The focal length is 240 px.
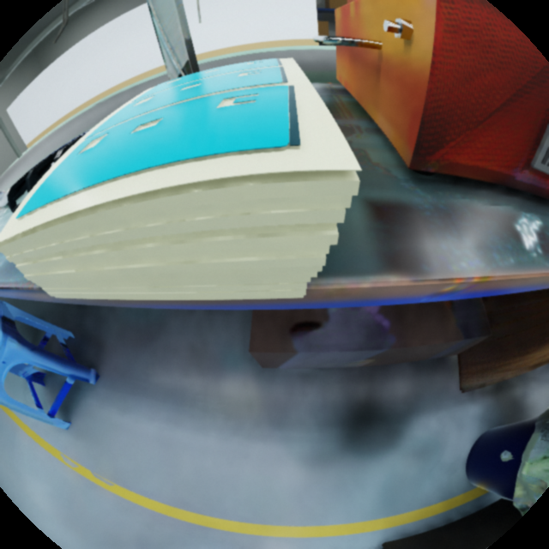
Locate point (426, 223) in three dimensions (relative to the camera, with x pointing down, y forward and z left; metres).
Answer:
(-0.026, 0.104, -0.078)

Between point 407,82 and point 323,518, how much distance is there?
93.7 centimetres

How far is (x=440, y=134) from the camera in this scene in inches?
3.55

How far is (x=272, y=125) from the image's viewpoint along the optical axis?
55 millimetres

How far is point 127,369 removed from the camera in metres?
0.786

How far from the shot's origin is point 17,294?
0.127 m

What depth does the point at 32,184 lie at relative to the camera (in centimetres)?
19.1

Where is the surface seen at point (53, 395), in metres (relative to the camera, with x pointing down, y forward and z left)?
(0.597, 0.711, 1.093)

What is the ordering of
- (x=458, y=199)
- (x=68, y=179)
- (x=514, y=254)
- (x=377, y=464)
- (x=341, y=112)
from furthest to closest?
(x=377, y=464) > (x=341, y=112) > (x=458, y=199) > (x=514, y=254) > (x=68, y=179)

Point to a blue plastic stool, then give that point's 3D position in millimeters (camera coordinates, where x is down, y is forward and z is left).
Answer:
(10, 335), at (204, 421, 875)

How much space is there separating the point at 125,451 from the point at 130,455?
0.089ft

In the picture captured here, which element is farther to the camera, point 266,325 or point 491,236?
point 266,325

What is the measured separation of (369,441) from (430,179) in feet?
2.523

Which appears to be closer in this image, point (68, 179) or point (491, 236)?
point (68, 179)

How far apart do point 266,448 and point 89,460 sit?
0.775m

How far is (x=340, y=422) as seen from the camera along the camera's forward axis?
2.074ft

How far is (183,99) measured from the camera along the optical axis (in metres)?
0.094

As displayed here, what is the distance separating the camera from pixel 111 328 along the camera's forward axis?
0.892m
